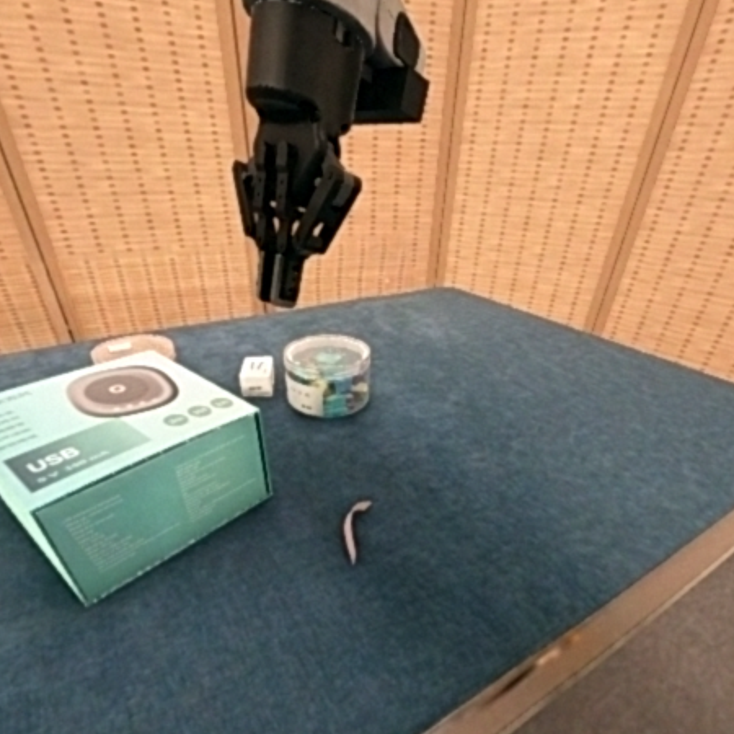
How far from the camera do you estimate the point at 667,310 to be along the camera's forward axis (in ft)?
3.793

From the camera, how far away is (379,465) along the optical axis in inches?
16.98

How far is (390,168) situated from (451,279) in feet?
1.131

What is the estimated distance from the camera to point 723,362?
42.61 inches

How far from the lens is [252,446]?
1.163 feet

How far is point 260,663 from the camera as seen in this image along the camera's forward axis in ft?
0.779

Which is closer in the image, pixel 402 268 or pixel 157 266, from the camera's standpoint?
pixel 157 266

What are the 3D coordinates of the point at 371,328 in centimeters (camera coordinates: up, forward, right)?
(4.8, 80.3, 0.9)

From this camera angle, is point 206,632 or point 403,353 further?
point 403,353

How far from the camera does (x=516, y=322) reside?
85.4 centimetres

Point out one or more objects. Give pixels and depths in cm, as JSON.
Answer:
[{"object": "clear round jar", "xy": [300, 393], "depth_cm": 51.1}, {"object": "teal box", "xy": [49, 454], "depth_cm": 28.7}]

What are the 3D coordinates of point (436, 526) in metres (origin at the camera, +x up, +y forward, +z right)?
(-0.144, 0.352, 0.061)

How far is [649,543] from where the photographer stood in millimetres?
336

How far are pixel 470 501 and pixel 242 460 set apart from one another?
0.209m

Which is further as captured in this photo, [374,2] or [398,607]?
[374,2]

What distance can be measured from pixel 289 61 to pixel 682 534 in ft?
1.509

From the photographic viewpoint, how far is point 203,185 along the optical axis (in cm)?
118.1

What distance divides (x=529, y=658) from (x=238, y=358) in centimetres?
55.7
